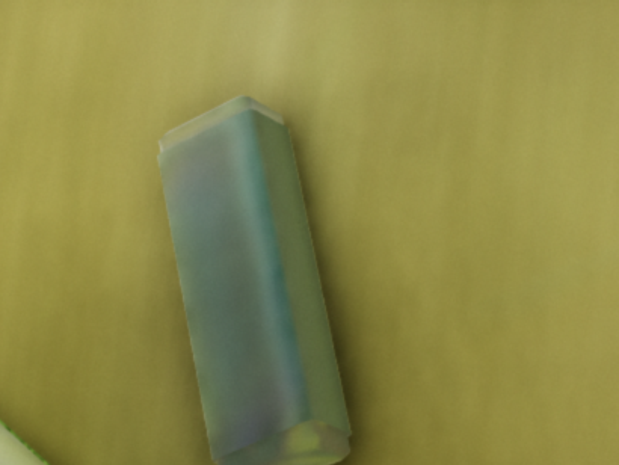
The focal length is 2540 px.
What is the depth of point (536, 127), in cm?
31.6
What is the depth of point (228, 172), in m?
0.331
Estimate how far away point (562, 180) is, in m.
0.312
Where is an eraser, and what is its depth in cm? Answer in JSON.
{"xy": [255, 394], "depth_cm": 32.0}
